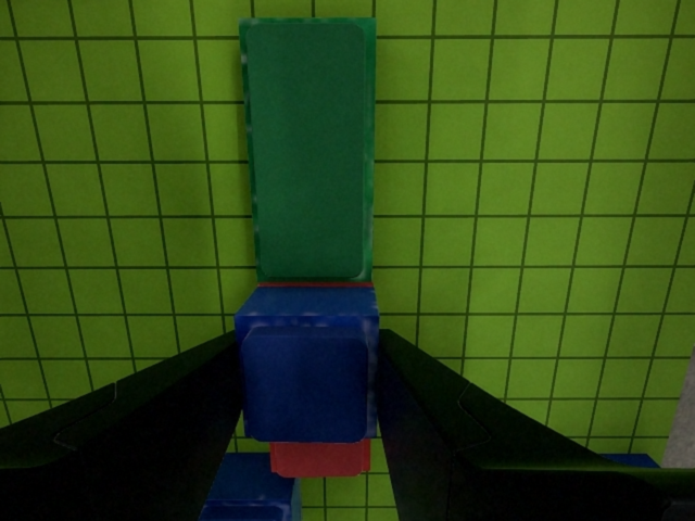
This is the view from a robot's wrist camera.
Query: Now find how far the spot at pixel [153, 70] is from the blue toy brick near [304, 355]. Give it in cm.
Result: 8.8
Query: How much distance separates the camera from the blue toy brick near [304, 355]? Give it in cm.
Result: 7.3
Query: Quick one: depth of the spot at pixel [611, 351]? Give it in cm.
Result: 11.7
Query: Tell me how far into the scene the green toy brick near [312, 178] sits, measured from the camera. Give it in cm.
Result: 8.4
Query: the spot at pixel [75, 475] vs the spot at pixel [651, 156], which is further away
Result: spot at pixel [651, 156]
Query: distance camera the spot at pixel [489, 330]
Give it in cm.
Result: 11.6
Query: Let me know the depth of the spot at pixel [153, 70]. Give it in cm.
Result: 9.6
